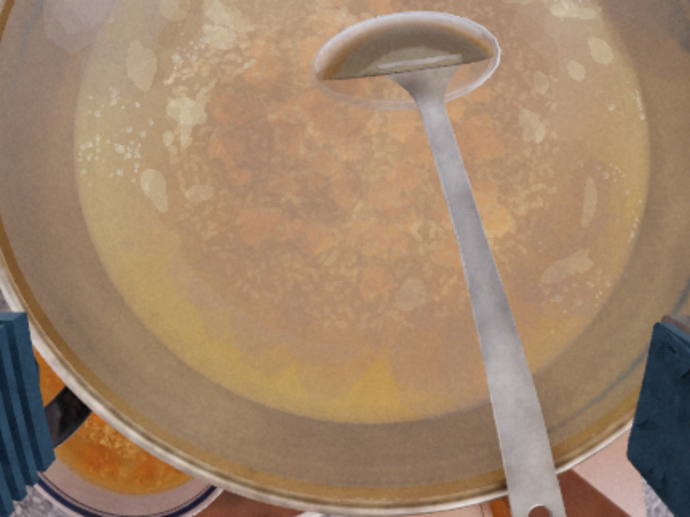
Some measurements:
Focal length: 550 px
[INFO] viewer distance to the grey metal ladle at (x=408, y=63) (cm): 24
[INFO] true distance the grey metal ladle at (x=408, y=63) to point (x=184, y=465) (cm): 20
[INFO] more distant of point (x=82, y=369) / point (x=631, y=442): point (x=82, y=369)
